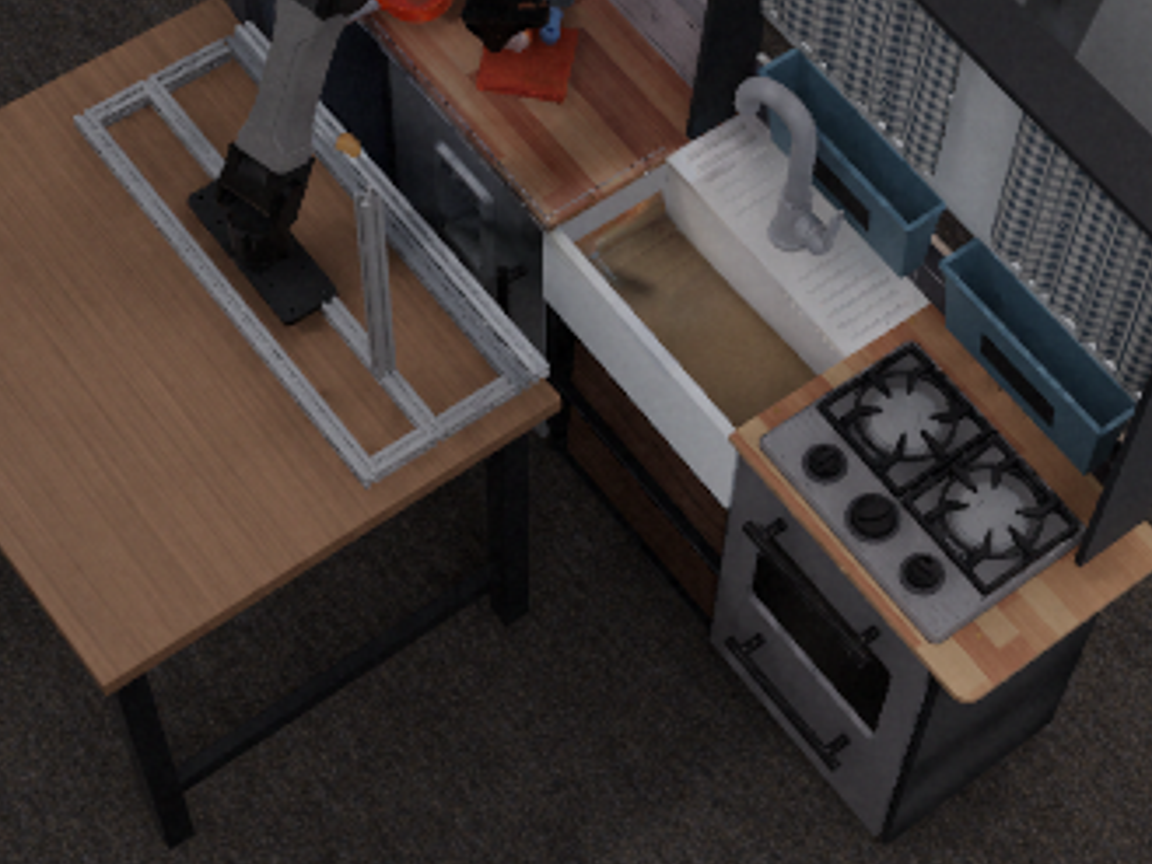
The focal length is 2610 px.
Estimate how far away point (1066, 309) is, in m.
2.63
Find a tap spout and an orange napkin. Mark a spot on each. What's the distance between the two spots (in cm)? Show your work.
Tap spout: pixel (800, 162), depth ≈ 278.6 cm
Orange napkin: pixel (547, 64), depth ≈ 300.6 cm
Gap across the image ≈ 32.0 cm
Depth gap = 300.6 - 278.6 = 22.0 cm
Distance = √(gap across the image² + depth gap²) = √(32.0² + 22.0²) = 38.8 cm
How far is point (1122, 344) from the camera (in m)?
2.58
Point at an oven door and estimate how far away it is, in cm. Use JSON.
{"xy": [779, 599], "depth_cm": 298.4}
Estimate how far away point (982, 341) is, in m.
2.76
